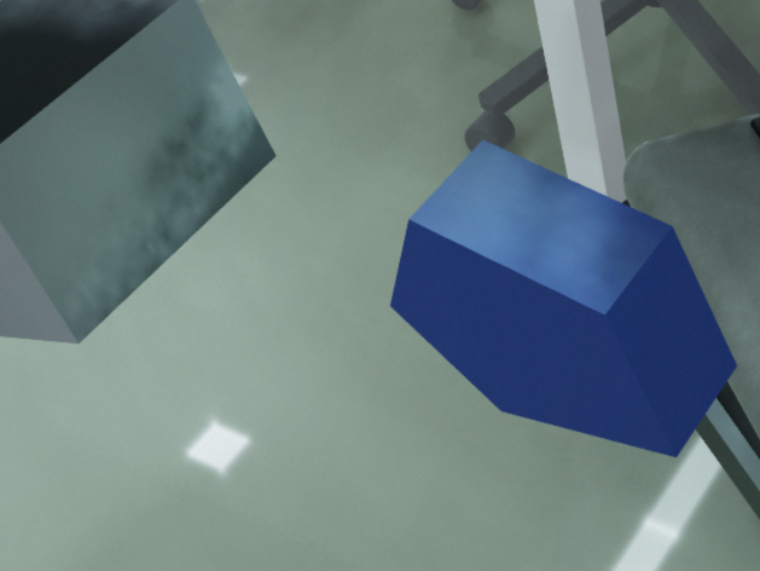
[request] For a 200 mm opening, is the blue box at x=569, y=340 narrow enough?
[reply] yes
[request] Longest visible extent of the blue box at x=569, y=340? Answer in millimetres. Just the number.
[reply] 154
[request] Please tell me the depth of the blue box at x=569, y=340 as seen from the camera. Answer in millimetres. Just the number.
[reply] 634
